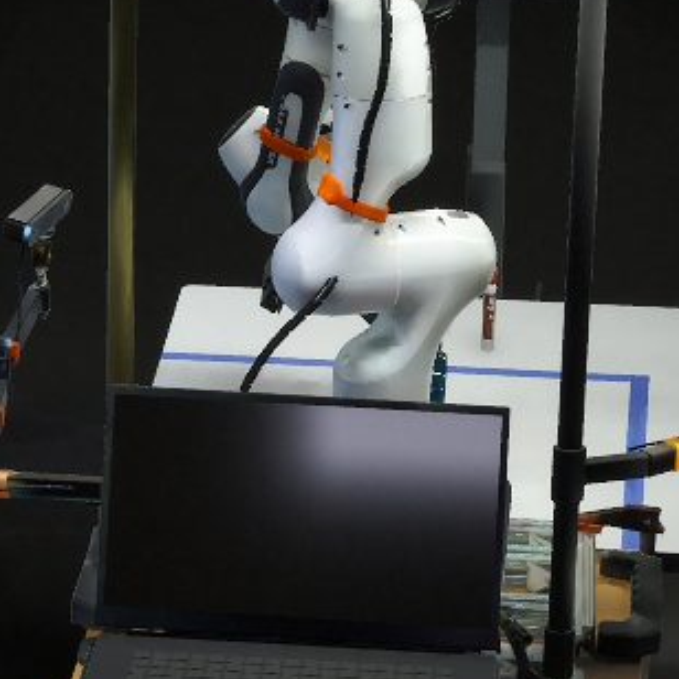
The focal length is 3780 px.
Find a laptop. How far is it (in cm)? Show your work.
Pixel: (395, 554)
Endpoints: (97, 573), (500, 596)
Apparent span = √((500 − 97)² + (596 − 573)²) = 404 px
Real span ≈ 41.0 cm
Depth = focal length × real span ÷ apparent span = 3780 × 41.0 ÷ 404 = 383.6 cm
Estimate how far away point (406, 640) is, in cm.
381.8
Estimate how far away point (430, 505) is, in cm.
381.8
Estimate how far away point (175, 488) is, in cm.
384.1
